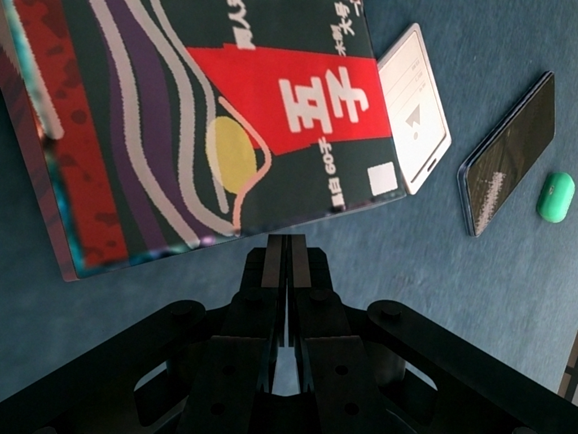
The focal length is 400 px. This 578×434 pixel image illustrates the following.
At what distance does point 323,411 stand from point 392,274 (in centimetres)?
22.8

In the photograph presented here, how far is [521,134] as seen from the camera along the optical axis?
356 mm

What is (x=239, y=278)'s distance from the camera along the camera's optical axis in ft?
0.649

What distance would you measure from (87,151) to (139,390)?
63mm

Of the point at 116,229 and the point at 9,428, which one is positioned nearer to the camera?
the point at 9,428

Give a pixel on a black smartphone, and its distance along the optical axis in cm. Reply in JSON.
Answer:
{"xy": [495, 157], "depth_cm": 33.5}

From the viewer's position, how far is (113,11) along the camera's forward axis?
4.43 inches

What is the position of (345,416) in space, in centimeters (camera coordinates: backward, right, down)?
(-7.0, 1.0, 3.4)

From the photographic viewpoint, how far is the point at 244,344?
3.37 inches

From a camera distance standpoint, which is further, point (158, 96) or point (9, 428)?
point (158, 96)

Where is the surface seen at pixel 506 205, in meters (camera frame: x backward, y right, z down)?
(-0.395, 0.213, -0.011)

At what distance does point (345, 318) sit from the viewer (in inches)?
3.98

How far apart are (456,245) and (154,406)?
11.87 inches

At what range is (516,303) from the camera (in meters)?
0.484

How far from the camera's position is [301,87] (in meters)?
0.152

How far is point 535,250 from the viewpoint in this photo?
485 mm

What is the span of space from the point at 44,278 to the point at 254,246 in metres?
0.090

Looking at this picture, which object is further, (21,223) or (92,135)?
(21,223)
